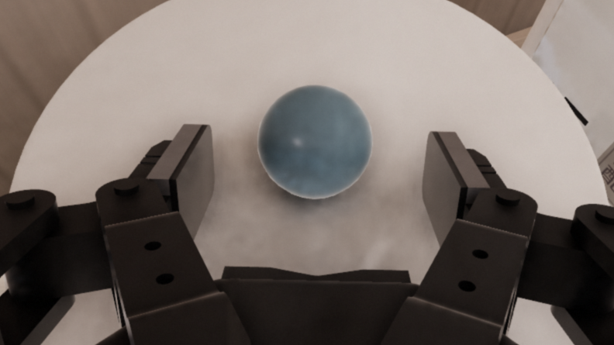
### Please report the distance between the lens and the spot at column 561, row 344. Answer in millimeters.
143 mm

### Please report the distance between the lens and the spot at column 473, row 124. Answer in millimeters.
176 mm

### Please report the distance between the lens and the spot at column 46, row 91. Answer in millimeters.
485 mm

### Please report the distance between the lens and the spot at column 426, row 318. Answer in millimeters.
66 mm

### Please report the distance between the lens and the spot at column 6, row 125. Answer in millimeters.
501 mm

